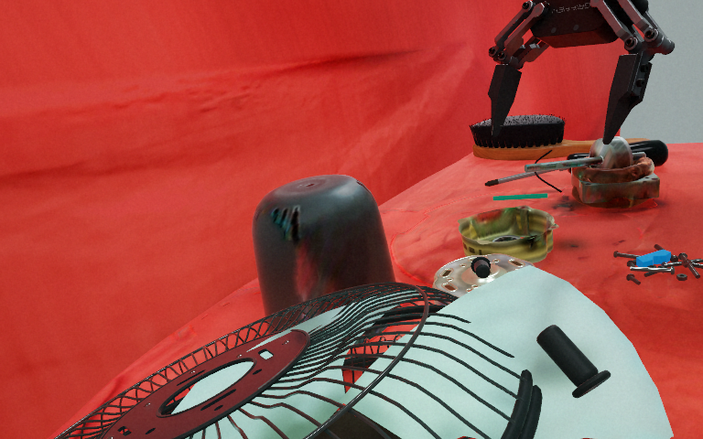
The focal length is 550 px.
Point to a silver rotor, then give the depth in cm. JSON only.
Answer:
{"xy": [618, 153], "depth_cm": 53.1}

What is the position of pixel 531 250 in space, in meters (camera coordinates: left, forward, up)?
(-0.152, 0.463, -0.026)

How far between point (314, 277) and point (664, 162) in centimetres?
46.3

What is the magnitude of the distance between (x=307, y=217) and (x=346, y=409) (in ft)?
0.744

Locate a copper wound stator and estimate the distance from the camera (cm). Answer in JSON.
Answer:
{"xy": [607, 196], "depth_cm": 53.3}

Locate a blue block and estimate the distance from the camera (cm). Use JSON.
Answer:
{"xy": [640, 262], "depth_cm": 42.4}

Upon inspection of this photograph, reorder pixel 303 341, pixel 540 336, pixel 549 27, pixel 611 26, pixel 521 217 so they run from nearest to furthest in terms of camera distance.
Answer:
pixel 540 336 < pixel 303 341 < pixel 611 26 < pixel 549 27 < pixel 521 217

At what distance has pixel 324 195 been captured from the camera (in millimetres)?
390

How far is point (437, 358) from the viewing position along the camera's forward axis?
0.208 metres

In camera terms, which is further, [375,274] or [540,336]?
[375,274]

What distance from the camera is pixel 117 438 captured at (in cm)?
22.7

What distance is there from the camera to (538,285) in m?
0.220

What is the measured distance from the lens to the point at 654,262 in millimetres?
427

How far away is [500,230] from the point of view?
1.757 ft

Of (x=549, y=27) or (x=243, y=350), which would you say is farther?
(x=549, y=27)

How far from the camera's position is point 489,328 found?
214 millimetres

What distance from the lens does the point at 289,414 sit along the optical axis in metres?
0.214

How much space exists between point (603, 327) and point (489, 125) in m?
0.621

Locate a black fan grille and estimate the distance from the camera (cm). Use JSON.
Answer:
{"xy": [146, 417], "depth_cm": 23.9}

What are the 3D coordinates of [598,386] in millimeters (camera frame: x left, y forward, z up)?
(-83, 185, -56)

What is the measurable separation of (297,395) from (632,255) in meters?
0.335
